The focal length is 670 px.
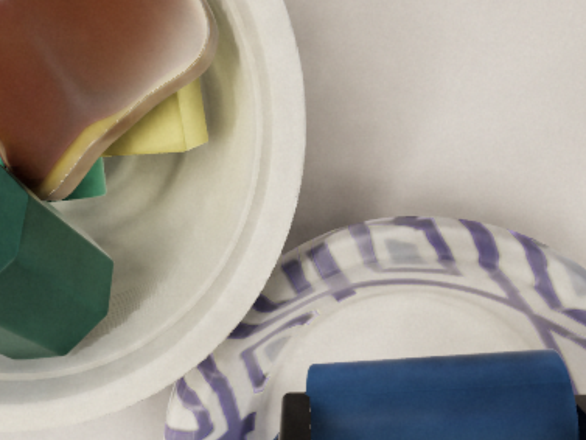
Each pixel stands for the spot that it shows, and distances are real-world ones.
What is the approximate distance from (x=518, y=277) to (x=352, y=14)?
0.309 ft

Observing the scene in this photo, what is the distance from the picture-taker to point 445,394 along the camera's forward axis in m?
0.150

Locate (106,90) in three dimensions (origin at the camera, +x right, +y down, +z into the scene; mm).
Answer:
(-45, -31, 165)

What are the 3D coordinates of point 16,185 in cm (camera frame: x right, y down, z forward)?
(-6.5, -0.8, 15.9)

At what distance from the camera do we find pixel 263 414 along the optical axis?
223 millimetres

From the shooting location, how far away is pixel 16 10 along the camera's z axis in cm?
16.6

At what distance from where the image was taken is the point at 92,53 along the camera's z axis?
165 millimetres

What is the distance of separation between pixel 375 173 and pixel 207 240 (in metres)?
0.059

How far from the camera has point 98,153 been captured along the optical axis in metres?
0.173

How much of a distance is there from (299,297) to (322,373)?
33 mm

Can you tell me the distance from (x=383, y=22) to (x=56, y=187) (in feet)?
0.359

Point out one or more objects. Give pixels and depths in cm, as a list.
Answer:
- blue block (488, 439): 14.6 cm

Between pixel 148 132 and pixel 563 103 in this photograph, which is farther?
pixel 563 103

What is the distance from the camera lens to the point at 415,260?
0.604 ft

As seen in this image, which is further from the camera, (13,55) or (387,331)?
(387,331)

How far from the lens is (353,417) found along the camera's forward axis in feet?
0.493

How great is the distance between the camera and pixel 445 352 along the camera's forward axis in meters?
0.221
